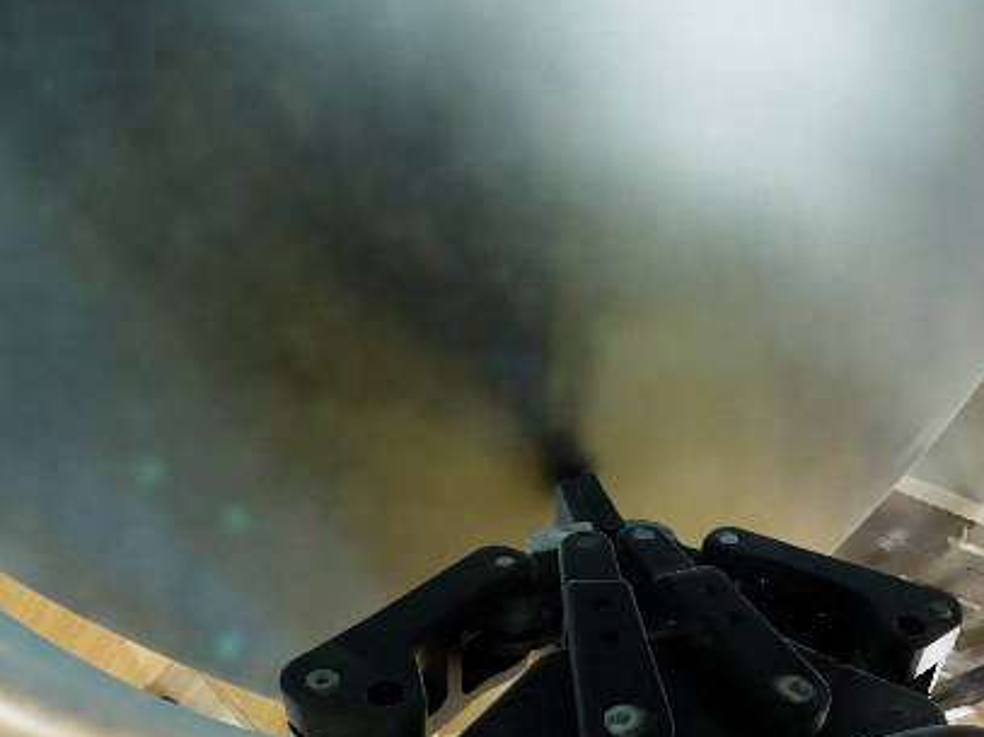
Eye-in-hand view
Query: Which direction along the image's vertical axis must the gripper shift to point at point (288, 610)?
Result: Down.
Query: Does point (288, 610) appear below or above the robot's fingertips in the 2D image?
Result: Point (288, 610) appears below the robot's fingertips in the 2D image.
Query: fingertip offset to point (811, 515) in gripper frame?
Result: 175 mm to the right, 70 mm down and 120 mm forward.
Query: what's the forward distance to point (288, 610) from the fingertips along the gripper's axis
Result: Around 10 mm forward.
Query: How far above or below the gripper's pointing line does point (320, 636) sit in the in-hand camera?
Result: Go 70 mm down.
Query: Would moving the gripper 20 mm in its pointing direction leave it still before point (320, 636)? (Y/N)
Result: Y
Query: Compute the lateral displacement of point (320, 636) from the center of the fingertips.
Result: 87 mm to the left, approximately.
